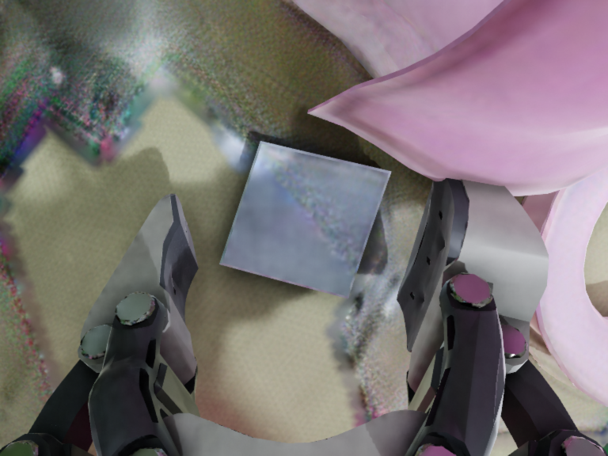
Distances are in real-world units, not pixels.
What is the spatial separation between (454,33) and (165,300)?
9.5cm

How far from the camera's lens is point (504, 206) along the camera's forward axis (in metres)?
0.082

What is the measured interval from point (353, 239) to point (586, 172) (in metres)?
0.074

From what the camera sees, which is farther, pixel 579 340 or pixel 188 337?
pixel 579 340

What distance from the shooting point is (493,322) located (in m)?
0.070

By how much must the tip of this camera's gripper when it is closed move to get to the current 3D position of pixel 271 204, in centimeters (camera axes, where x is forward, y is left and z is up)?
(1.3, 1.1, -0.2)

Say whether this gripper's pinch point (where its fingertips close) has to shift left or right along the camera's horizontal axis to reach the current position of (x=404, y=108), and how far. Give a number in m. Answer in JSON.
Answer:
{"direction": "right", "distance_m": 0.018}

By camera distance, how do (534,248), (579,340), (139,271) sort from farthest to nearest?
(579,340) → (139,271) → (534,248)

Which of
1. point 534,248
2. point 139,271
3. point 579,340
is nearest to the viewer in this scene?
point 534,248

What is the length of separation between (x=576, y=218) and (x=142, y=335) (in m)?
0.132

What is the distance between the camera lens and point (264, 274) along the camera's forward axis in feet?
0.474

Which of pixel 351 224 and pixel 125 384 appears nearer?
pixel 125 384

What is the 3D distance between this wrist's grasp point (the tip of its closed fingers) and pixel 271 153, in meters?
0.022

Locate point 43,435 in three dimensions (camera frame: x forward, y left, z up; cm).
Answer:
(7.4, 4.9, -3.9)

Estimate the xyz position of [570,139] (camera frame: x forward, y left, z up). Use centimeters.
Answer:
(6.2, -4.2, 1.4)

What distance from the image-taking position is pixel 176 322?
0.094m

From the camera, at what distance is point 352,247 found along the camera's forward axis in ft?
0.474

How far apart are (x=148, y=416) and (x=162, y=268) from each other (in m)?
0.043

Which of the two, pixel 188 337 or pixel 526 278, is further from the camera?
pixel 188 337

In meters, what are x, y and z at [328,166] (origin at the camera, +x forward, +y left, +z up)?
(0.143, -0.009, 0.022)

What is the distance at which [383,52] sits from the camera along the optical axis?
13.6cm

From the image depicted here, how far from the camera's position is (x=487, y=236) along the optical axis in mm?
79

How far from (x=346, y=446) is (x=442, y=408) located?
0.016 metres

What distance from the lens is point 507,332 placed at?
0.269 ft

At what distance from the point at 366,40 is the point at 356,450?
12.6cm

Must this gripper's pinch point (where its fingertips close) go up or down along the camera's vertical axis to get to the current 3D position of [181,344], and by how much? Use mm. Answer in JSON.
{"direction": "down", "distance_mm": 39}

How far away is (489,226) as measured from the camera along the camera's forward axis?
3.14 inches
